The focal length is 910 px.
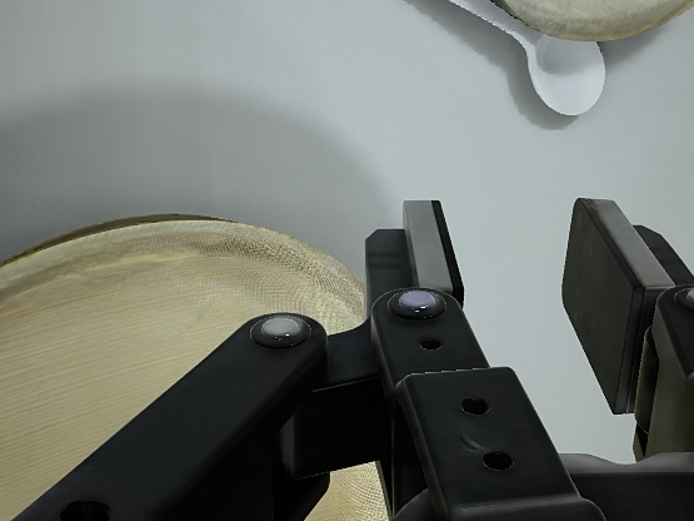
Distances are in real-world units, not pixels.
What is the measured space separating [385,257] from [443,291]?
20 mm

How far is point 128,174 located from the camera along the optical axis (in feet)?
0.945

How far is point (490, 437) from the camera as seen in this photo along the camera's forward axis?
8.7cm

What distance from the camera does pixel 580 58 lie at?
1.364ft

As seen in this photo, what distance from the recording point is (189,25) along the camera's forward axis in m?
0.287

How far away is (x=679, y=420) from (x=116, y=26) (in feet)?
0.705

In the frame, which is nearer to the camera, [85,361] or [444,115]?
[85,361]

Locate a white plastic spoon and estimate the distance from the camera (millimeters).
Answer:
[550, 65], 409 millimeters

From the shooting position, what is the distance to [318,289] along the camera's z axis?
12.37 inches

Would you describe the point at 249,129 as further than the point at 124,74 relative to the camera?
Yes

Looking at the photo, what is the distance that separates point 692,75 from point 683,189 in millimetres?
66

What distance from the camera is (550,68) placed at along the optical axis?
1.342 ft

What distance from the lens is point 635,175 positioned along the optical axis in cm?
48.5

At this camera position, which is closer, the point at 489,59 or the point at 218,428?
the point at 218,428

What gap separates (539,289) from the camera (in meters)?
0.457

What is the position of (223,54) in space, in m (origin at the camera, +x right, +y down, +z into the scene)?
(-0.040, -0.067, 0.298)

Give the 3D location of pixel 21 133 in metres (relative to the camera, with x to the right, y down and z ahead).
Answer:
(-0.093, -0.036, 0.262)

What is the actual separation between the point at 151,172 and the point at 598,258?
182 millimetres
